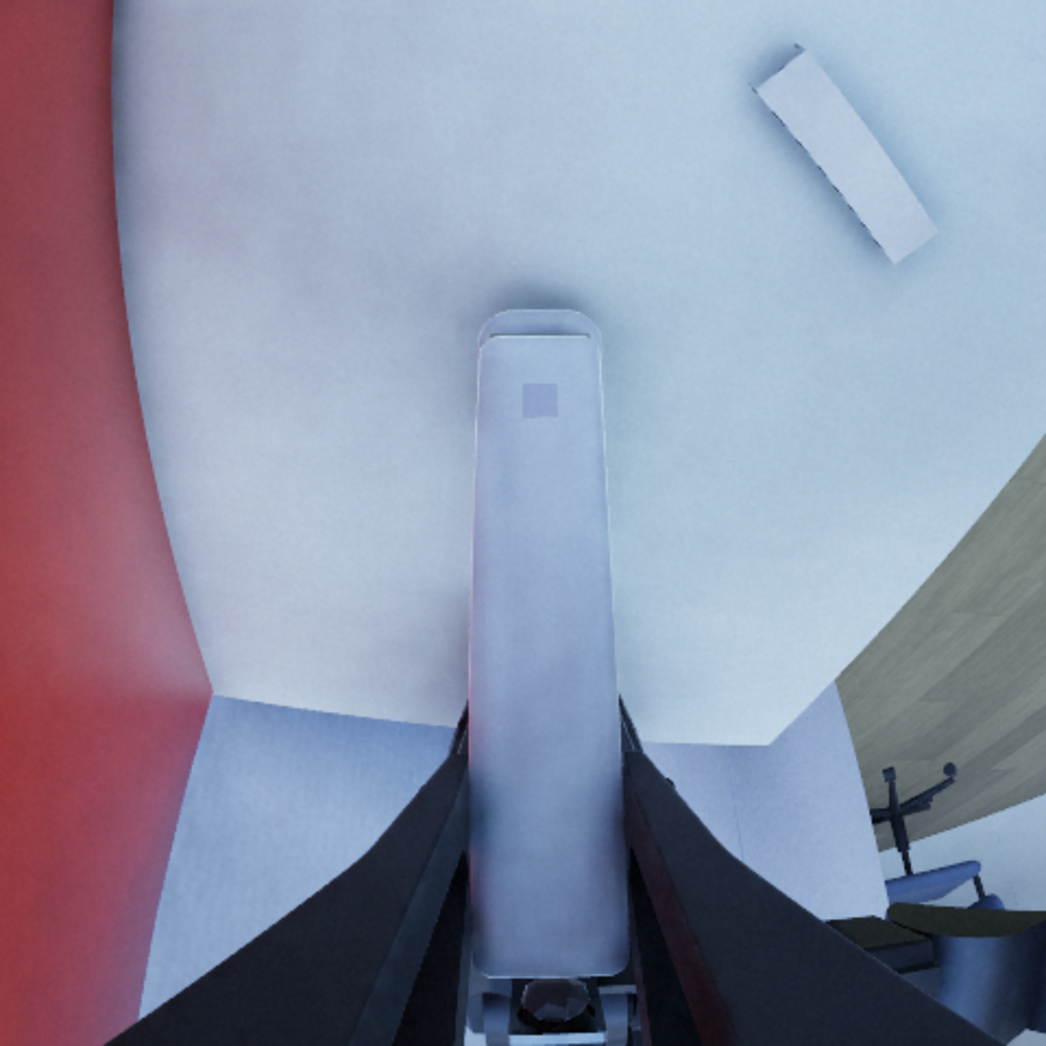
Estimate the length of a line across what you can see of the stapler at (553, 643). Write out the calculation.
Physical span ≈ 2.2 cm
Opposite edges: (468, 645), (616, 642)
Span in the image = √((616 - 468)² + (645 - 642)²) = 148 px
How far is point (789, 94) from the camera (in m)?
0.112
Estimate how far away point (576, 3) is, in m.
0.104
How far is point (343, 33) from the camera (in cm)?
10.5
